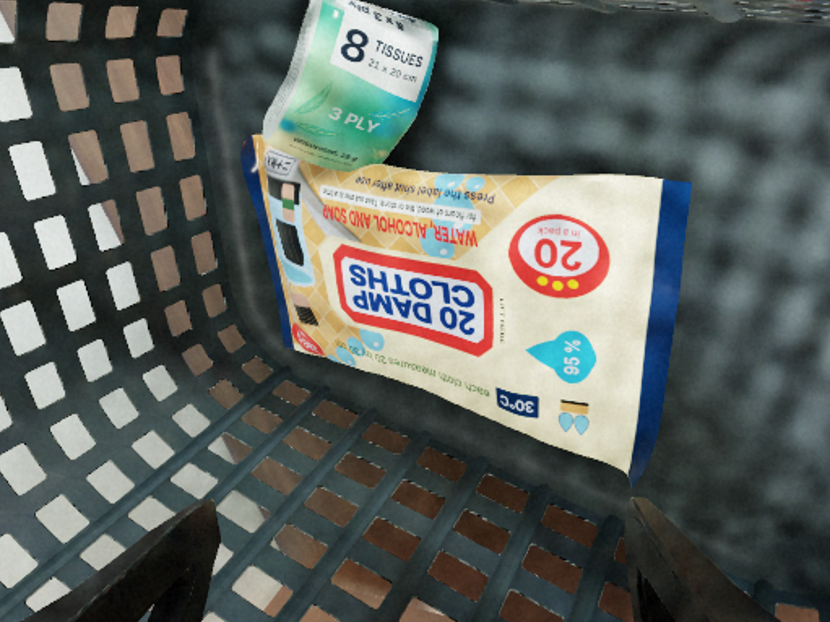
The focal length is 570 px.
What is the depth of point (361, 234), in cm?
25.3
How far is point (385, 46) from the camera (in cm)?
21.0
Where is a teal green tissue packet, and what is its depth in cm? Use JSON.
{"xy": [325, 104], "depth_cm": 22.0}
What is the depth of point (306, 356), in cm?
36.0
